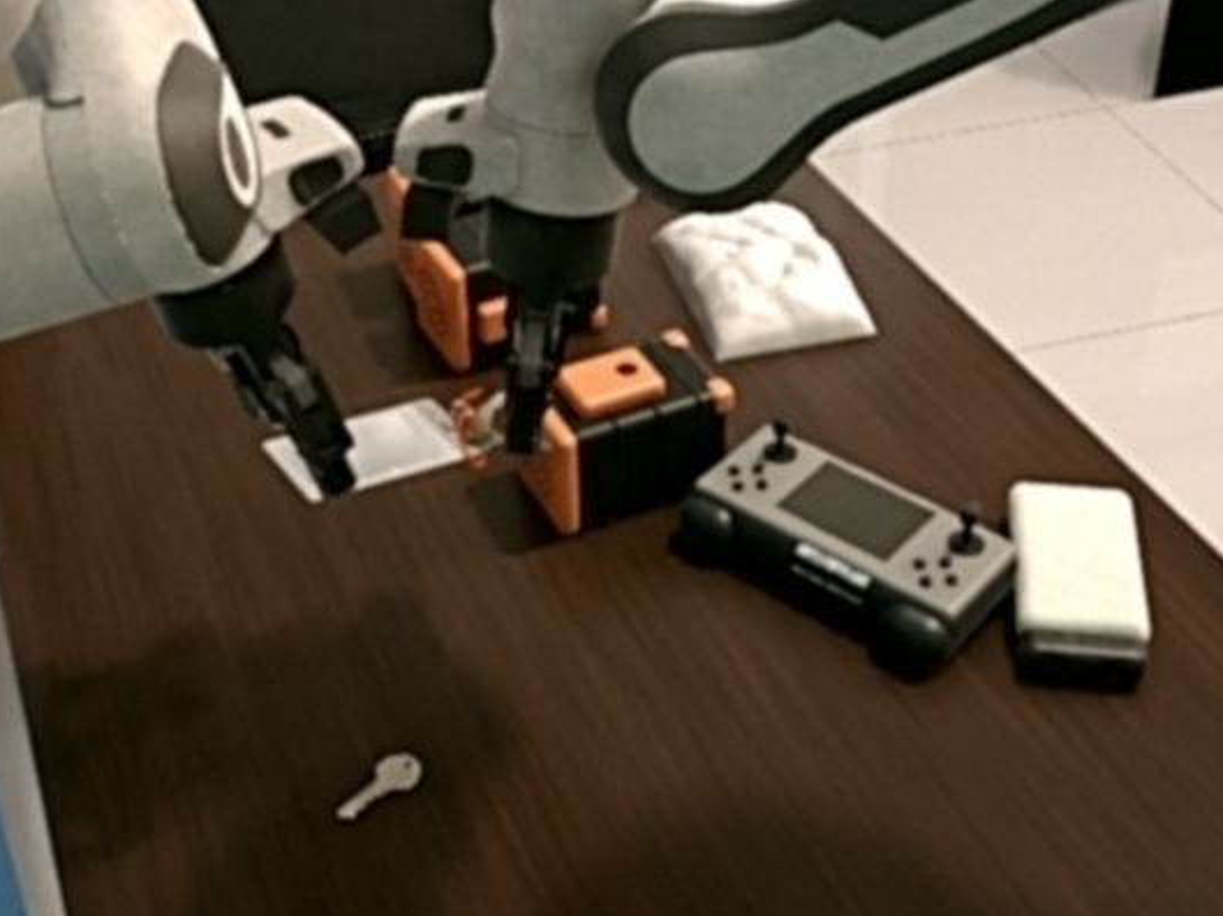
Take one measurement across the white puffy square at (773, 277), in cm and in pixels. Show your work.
Actual span ~ 11.9 cm
Opposite edges: (696, 319), (830, 247)
Span in pixels = sqrt((830 - 696)**2 + (319 - 247)**2) = 152 px
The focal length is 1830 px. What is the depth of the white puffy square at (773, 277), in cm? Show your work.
Depth = focal length * actual span / span in pixels = 1830 * 11.9 / 152 = 143.3 cm
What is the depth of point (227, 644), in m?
1.137
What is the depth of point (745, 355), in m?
1.361
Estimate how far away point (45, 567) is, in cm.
120.3
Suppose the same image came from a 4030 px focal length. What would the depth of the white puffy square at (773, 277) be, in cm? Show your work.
Depth = focal length * actual span / span in pixels = 4030 * 11.9 / 152 = 315.5 cm
